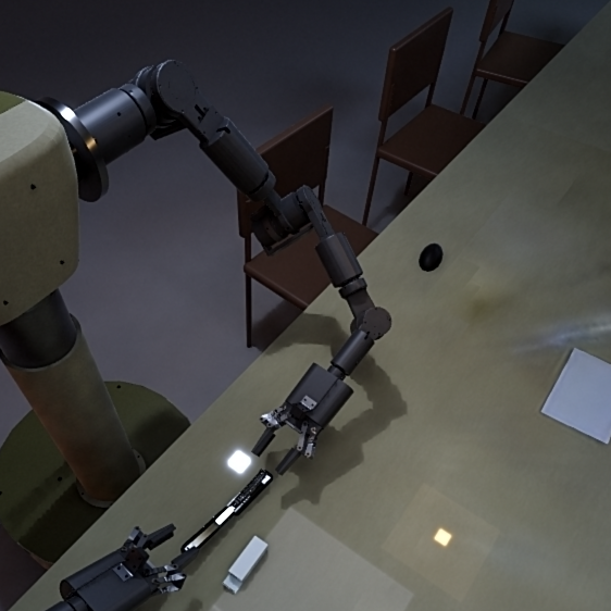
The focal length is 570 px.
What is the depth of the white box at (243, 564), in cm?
99.3
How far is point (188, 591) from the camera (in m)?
1.00
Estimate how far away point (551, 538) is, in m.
1.05
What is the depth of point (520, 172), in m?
1.69
